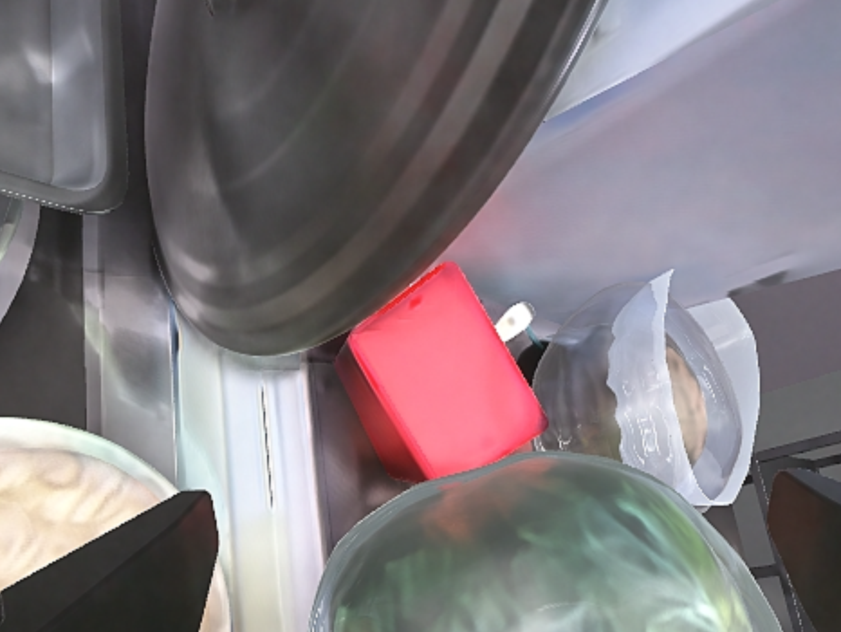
Question: The surface at (244,130) vs the surface at (686,2), closer to tool tip?
(A) the surface at (244,130)
(B) the surface at (686,2)
Answer: (B)

Question: Does the surface at (249,94) lie closer than 0.7 m to the tips of the claw?
(A) Yes
(B) No
Answer: (A)

